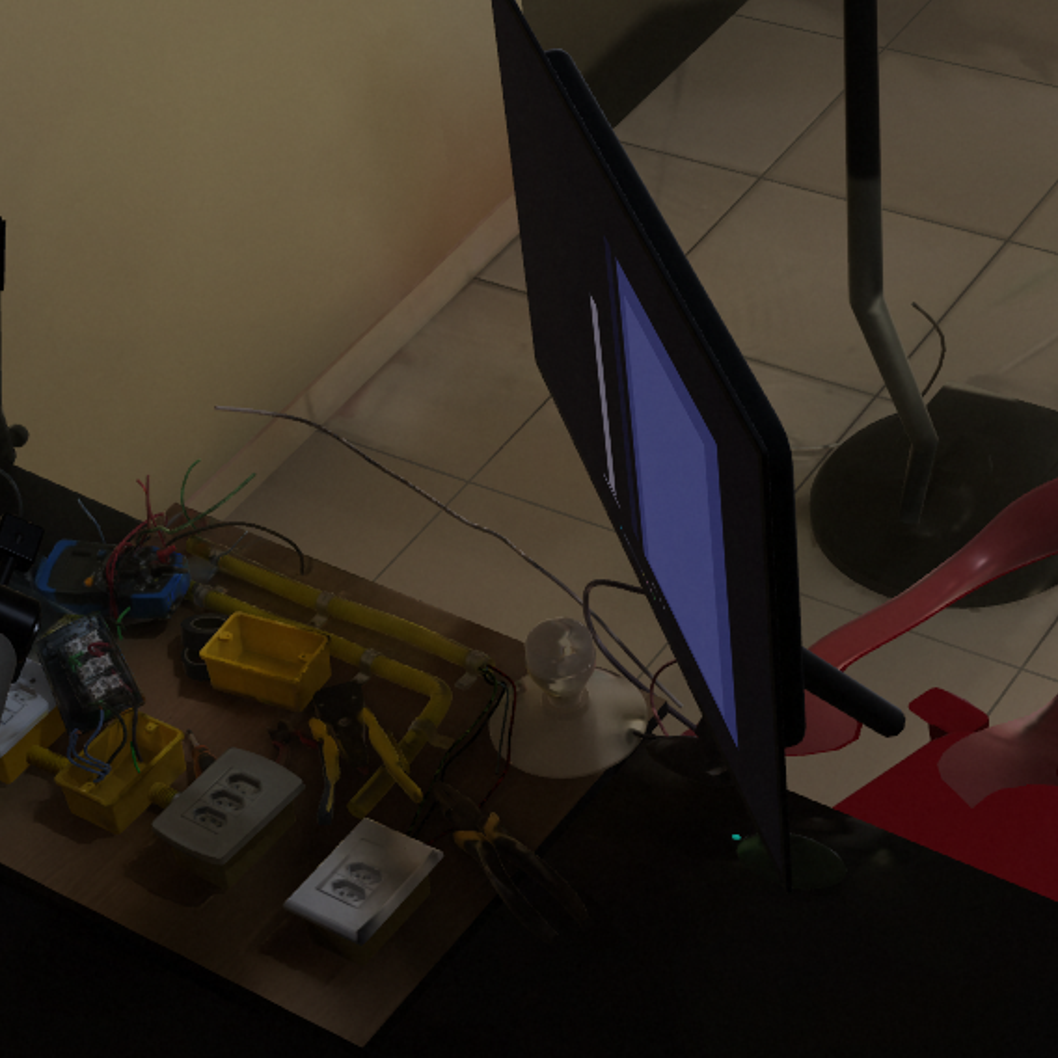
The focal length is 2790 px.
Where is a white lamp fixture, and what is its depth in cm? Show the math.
Pixel: (598, 723)
Edges: (576, 776), (586, 626)
Size in pixels = √((586 − 576)² + (776 − 626)²) = 150 px
True size ≈ 13.3 cm
Depth = focal length × true size / size in pixels = 2790 × 13.3 / 150 = 247.4 cm
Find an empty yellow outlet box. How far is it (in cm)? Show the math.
Pixel: (230, 656)
Edges: (205, 645), (329, 677)
Size in pixels = √((329 − 205)² + (677 − 645)²) = 128 px
True size ≈ 11.9 cm
Depth = focal length × true size / size in pixels = 2790 × 11.9 / 128 = 259.4 cm
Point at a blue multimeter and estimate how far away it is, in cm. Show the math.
Pixel: (168, 572)
Edges: (110, 580), (191, 580)
Size in pixels = 191 − 110 = 81 px
True size ≈ 8.1 cm
Depth = focal length × true size / size in pixels = 2790 × 8.1 / 81 = 279.0 cm
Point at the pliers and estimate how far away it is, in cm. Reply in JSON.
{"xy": [479, 833], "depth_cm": 240.6}
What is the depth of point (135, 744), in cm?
251.9
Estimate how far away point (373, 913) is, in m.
2.305
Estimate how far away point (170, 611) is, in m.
2.656
